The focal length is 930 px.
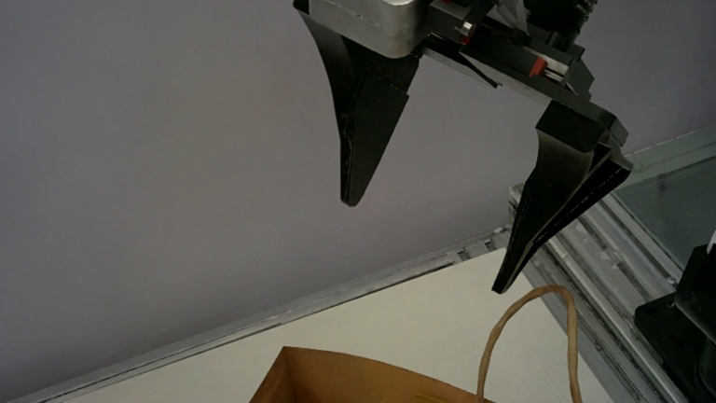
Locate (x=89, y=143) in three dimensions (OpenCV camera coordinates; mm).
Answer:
(-218, -47, 760)

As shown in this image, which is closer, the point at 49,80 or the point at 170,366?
the point at 49,80

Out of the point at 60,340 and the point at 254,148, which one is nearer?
the point at 254,148

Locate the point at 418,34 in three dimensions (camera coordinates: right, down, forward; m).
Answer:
(0.019, -0.053, 0.297)

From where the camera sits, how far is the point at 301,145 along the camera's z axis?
83.9 centimetres

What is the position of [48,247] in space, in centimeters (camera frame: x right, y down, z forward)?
(-26.8, 4.0, 80.8)

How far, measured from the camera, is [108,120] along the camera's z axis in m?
0.753

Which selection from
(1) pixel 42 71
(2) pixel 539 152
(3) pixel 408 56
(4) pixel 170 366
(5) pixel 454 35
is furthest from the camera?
(4) pixel 170 366

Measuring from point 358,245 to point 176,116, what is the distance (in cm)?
25.5

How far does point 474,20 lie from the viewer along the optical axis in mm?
288

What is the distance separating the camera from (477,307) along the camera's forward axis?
0.861 metres

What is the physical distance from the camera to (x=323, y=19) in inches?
12.04

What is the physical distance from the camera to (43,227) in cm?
79.3

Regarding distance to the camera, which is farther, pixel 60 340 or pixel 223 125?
pixel 60 340

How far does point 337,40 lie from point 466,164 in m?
0.571

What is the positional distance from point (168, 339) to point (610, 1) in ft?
1.755

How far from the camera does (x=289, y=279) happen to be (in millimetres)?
938

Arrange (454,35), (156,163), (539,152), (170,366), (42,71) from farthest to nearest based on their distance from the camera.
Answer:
(170,366), (156,163), (42,71), (539,152), (454,35)

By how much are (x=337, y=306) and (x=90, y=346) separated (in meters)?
0.241

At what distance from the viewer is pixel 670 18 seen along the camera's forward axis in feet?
2.977

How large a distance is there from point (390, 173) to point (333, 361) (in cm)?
40.8

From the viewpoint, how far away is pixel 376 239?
0.947m

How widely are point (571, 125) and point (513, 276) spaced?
0.115 m
